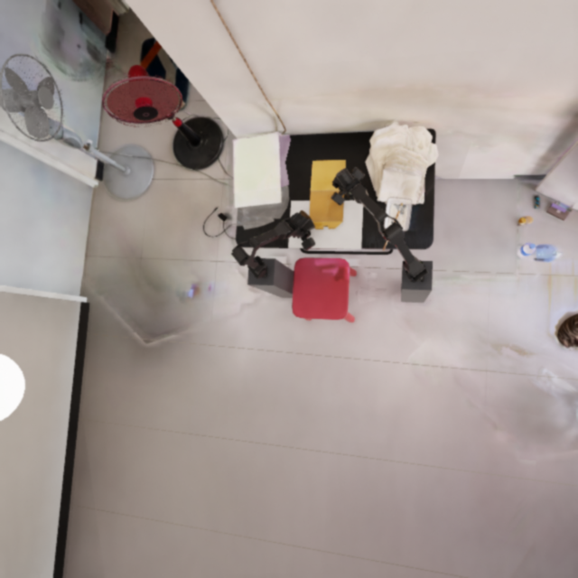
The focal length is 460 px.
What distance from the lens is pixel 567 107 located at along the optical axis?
2.00 meters

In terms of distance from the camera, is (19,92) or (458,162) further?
(458,162)

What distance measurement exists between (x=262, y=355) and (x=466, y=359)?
50.70 inches

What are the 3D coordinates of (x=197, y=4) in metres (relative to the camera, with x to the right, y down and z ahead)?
(-0.301, -0.934, 1.521)

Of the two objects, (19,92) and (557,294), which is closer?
(19,92)

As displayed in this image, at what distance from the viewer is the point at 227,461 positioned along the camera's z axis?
3076 mm

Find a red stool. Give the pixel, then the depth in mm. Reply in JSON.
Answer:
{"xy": [331, 286], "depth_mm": 2613}

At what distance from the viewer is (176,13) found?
1575mm

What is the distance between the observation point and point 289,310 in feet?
10.16

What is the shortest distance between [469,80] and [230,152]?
1.86 m

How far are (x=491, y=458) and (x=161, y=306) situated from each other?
7.705 feet

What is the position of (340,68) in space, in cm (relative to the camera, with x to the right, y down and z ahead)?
(20.5, -87.3, 183.4)

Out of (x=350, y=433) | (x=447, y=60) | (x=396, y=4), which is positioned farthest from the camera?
(x=350, y=433)

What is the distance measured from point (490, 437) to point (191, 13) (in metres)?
2.64

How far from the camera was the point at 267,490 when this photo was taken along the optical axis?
299.5 cm

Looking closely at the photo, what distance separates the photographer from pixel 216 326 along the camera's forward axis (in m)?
3.20

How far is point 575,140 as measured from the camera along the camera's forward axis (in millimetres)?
2279

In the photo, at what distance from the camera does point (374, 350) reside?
294.3cm
